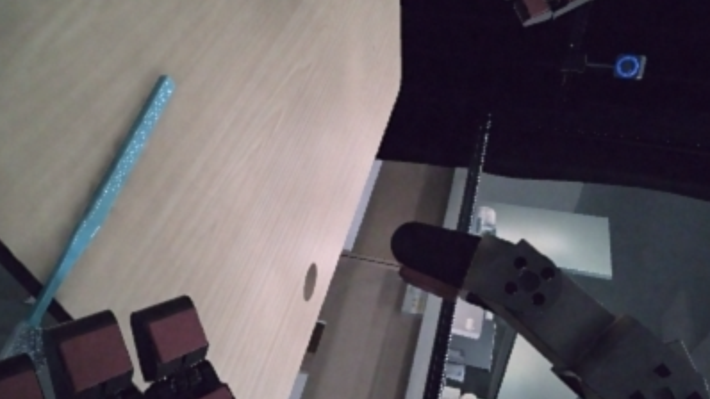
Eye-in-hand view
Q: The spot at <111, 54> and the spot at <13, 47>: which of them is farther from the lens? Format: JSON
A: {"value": "spot at <111, 54>"}
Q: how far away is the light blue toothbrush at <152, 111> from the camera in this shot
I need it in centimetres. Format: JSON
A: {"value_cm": 30.3}
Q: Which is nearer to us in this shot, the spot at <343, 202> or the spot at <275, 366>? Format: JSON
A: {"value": "spot at <275, 366>"}
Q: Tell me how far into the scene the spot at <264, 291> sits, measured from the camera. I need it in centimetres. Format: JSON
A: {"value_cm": 53.2}
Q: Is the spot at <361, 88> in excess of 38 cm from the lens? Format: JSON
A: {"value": true}
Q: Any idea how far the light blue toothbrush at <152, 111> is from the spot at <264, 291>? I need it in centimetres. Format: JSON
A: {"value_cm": 27.1}
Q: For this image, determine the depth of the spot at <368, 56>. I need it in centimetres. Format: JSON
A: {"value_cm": 79.5}
